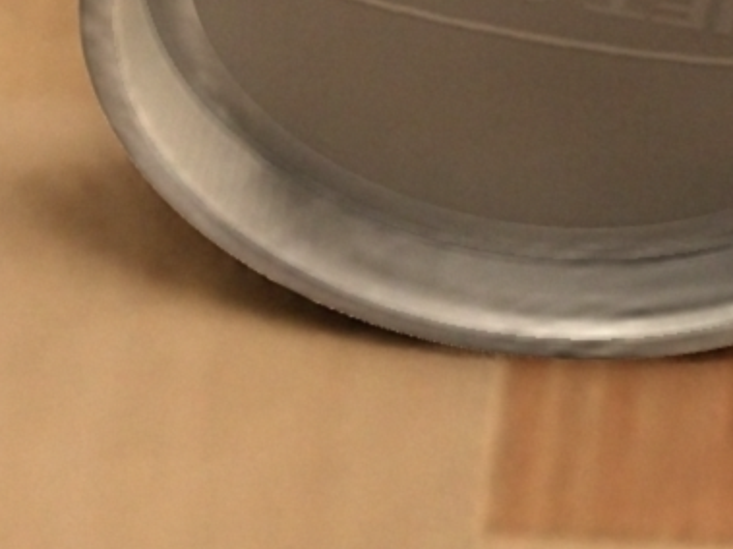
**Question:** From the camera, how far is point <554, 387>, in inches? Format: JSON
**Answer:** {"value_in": 18.1}

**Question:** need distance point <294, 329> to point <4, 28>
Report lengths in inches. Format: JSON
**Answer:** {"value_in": 1.5}

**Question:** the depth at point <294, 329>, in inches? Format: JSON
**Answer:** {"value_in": 18.3}

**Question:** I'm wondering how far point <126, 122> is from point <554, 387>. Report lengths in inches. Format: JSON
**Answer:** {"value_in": 1.6}

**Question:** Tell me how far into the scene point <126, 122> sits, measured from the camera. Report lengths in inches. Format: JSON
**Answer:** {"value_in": 17.5}

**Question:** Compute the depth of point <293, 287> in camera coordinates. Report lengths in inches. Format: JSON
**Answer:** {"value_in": 18.0}

